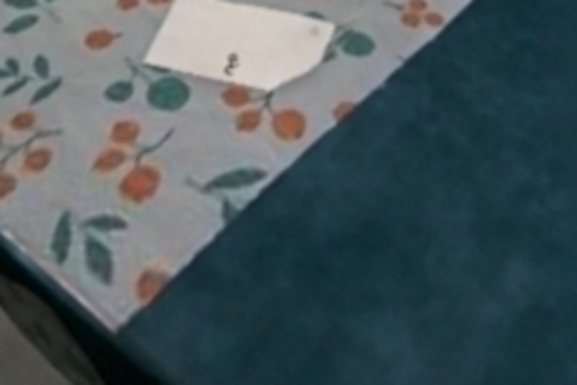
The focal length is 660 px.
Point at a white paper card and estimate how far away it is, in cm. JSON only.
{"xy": [238, 45], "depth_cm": 52.9}
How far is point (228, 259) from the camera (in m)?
0.429
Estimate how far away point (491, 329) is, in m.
0.425
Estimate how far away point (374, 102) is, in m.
0.519
